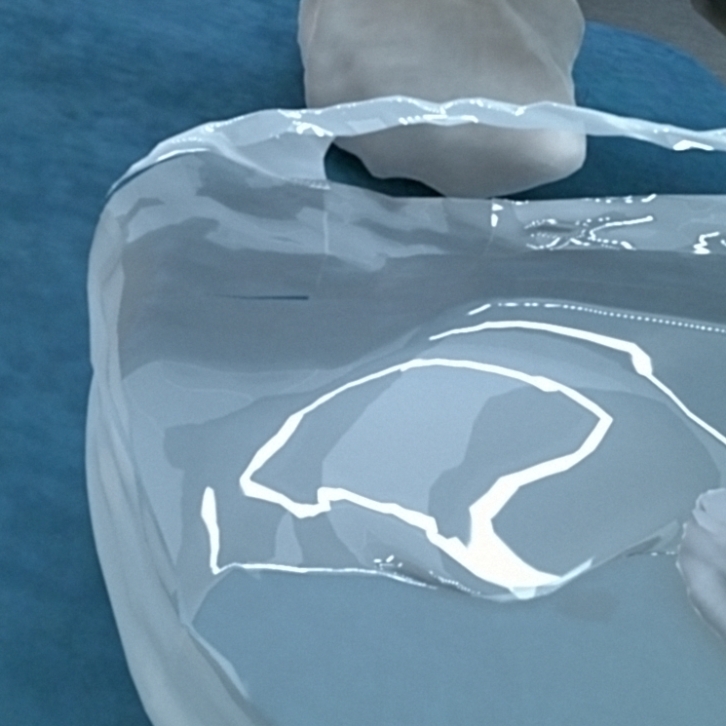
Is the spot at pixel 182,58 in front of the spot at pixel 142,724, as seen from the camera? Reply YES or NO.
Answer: NO.
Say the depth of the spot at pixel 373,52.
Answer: 49.2 cm.
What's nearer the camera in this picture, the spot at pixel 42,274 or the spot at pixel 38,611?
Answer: The spot at pixel 38,611.
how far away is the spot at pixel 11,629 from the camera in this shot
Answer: 28.3 cm.
